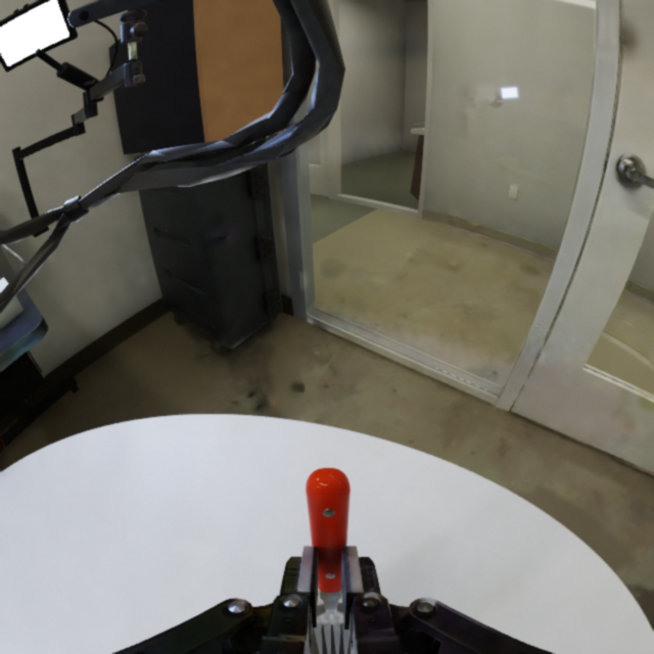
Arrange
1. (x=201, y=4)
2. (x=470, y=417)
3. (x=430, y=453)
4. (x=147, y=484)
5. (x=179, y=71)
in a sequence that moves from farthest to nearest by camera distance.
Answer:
(x=470, y=417), (x=430, y=453), (x=179, y=71), (x=201, y=4), (x=147, y=484)

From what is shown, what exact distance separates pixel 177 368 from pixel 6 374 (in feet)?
2.77

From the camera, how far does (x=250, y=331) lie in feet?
4.95

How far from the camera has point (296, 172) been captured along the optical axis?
1.24 meters

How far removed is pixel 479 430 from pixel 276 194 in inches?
50.69

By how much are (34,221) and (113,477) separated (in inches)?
13.07

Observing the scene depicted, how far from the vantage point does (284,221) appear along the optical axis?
1.44 metres

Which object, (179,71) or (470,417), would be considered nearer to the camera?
(179,71)

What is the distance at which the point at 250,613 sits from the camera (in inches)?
3.07

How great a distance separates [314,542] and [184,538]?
209 mm

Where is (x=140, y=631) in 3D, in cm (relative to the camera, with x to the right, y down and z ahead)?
(-16.2, 26.5, 17.2)

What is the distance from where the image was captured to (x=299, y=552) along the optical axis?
0.25 m

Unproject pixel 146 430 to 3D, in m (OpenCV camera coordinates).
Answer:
(-0.216, 0.124, 0.348)

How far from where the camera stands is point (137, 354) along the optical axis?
1.53m

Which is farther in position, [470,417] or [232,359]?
[232,359]

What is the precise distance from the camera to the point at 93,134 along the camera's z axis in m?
1.06

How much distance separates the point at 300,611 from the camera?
0.08 meters

